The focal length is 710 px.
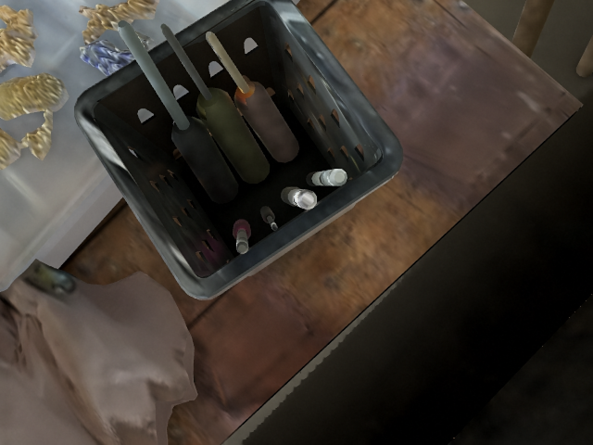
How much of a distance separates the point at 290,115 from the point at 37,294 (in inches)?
6.66

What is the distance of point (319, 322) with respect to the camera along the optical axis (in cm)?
39.3

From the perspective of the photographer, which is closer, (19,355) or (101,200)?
(19,355)

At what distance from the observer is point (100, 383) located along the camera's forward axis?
1.147ft

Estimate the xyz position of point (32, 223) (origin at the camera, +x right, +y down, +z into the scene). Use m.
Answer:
(-0.137, 0.001, 0.370)

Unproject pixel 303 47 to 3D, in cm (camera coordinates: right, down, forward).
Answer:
(0.3, -7.4, 30.4)

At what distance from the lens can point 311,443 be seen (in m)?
1.058

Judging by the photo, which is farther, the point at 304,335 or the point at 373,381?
the point at 373,381

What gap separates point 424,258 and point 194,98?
789mm

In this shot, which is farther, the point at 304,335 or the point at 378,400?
the point at 378,400

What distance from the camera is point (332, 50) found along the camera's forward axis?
0.419 meters

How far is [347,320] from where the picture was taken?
1.285 feet

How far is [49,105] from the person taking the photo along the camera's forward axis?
0.379 metres

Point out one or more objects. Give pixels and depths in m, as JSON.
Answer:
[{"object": "mauve-brown screwdriver", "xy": [259, 114], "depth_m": 0.354}, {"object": "black screwdriver", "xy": [217, 174], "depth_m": 0.372}, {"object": "olive-green screwdriver", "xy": [242, 144], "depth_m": 0.363}, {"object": "gold jewelry", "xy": [41, 95], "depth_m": 0.379}, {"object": "gold chain", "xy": [142, 9], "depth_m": 0.383}, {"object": "small silver cylinder", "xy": [313, 180], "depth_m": 0.358}]

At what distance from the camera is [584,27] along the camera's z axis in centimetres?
113.0

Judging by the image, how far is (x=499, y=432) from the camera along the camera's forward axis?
2.820 feet

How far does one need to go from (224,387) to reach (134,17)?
207mm

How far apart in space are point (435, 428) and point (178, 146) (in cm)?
82.2
